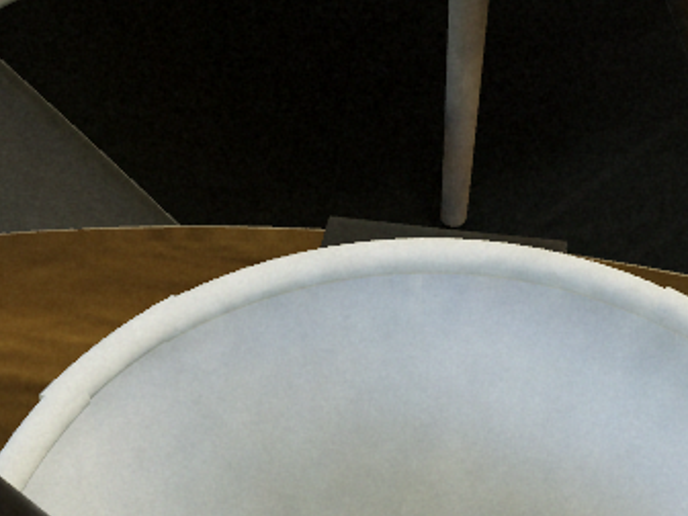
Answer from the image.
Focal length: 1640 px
[request] How far does the camera sit from the spot at 431,11? Round it.
[reply] 194 cm
[request] Checking: how far is the spot at 629,58 from the spot at 431,11? Round it.
[reply] 24 cm
[request] Pick the nearer of the spot at 273,285 and the spot at 607,64.
[reply] the spot at 273,285
[request] What's the distance from my viewpoint to the spot at 476,168? Round it.
[reply] 178 cm
[request] distance camera the spot at 533,142
Round it.
[reply] 180 cm
[request] Find the distance between the spot at 629,58 and the camera. Round it.
[reply] 188 cm
